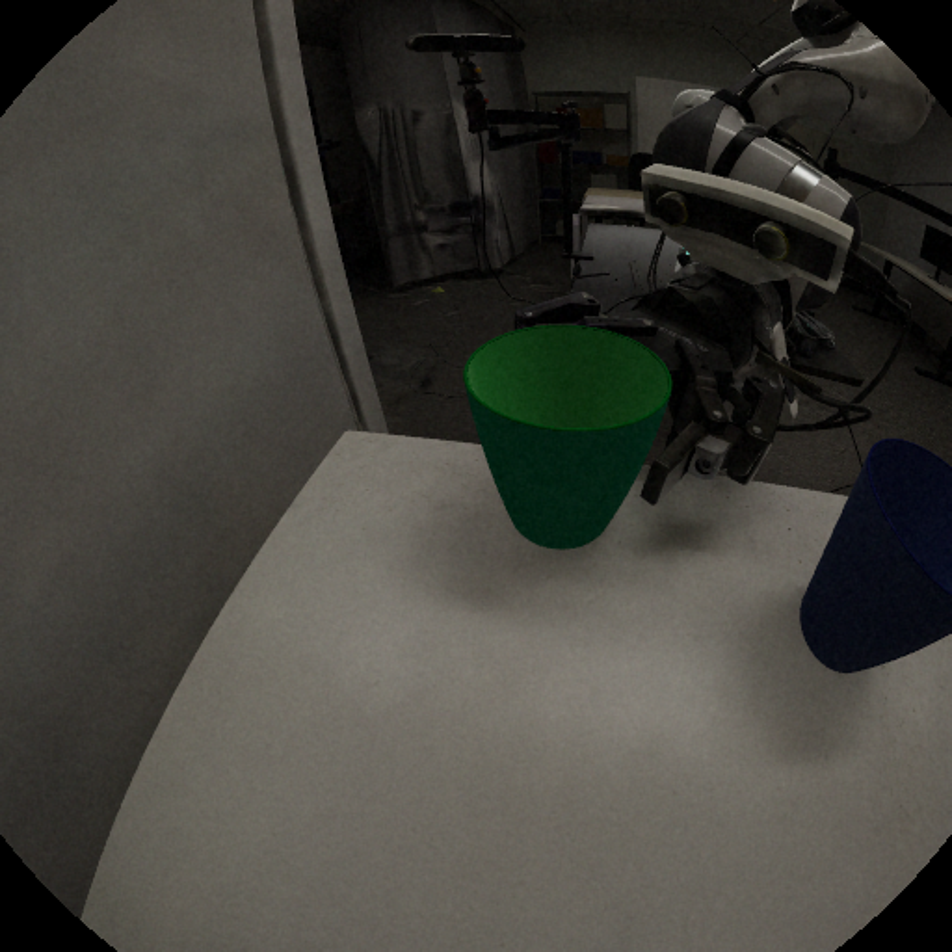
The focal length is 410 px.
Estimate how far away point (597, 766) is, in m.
0.11
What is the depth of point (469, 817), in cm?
10.5
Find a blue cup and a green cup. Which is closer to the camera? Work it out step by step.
Blue cup: pixel (897, 510), depth ≈ 11.2 cm
Green cup: pixel (542, 415), depth ≈ 19.8 cm
Depths: 11.2 < 19.8
Answer: blue cup
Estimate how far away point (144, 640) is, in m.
0.18
